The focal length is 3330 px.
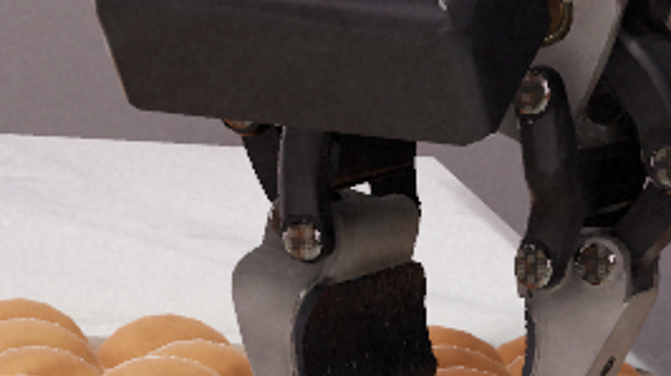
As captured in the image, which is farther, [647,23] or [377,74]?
[647,23]

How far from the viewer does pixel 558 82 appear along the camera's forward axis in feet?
2.011

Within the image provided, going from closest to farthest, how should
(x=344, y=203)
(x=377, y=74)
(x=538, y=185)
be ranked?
(x=377, y=74), (x=538, y=185), (x=344, y=203)

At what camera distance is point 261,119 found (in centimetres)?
54.3

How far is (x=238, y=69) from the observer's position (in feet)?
1.760

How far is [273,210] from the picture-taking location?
0.652 meters

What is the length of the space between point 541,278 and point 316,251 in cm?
4.4

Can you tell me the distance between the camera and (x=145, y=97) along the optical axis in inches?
21.68

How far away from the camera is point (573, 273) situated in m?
0.628

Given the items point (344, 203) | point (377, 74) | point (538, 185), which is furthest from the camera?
point (344, 203)

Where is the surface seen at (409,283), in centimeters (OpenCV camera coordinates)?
(1.5, 1.9, 67.7)

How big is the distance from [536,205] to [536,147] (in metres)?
0.013

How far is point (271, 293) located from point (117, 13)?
112 millimetres

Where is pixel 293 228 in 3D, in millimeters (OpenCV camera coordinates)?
(-8, 8, 636)

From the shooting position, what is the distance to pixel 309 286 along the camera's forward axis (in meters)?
0.637

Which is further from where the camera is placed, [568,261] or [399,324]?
[399,324]

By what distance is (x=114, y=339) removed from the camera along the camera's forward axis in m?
0.998

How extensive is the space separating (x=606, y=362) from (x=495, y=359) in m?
0.374

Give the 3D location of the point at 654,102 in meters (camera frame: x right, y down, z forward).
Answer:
(0.059, -0.016, 0.615)

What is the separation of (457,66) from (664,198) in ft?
0.380

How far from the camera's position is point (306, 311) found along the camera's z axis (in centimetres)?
63.4

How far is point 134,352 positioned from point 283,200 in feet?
1.178
